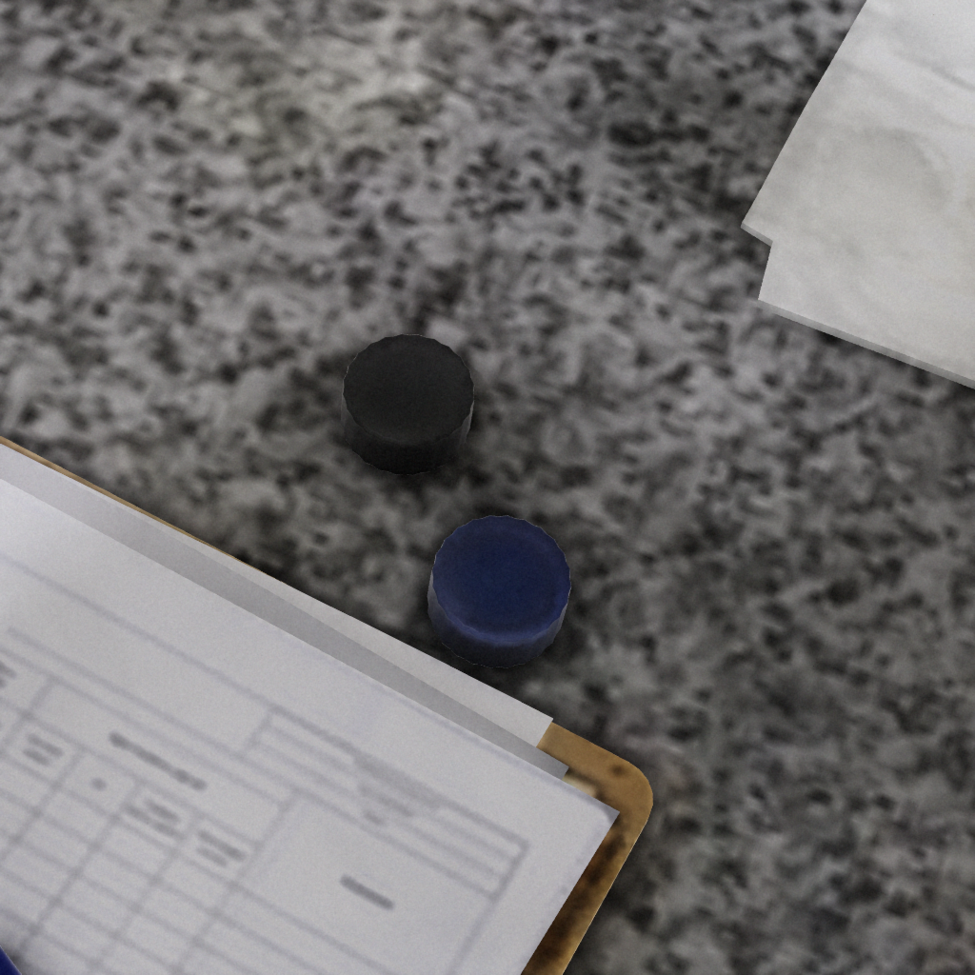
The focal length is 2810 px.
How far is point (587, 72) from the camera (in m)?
0.589
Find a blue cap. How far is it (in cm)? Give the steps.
Position in the image: (489, 587)
Endpoints: (480, 664), (516, 519)
Apparent size = sqrt((516 - 480)^2 + (664 - 519)^2) = 149 px
Physical size: about 2.8 cm
Distance from the camera = focal length * physical size / apparent size = 2810 * 2.8 / 149 = 52.8 cm
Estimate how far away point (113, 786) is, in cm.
49.0
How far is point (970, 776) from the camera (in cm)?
52.2
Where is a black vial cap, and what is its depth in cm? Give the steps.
Position in the image: (393, 423)
Endpoints: (407, 334), (407, 475)
Apparent size = 475 - 334 = 141 px
Physical size: about 2.7 cm
Distance from the camera = focal length * physical size / apparent size = 2810 * 2.7 / 141 = 53.8 cm
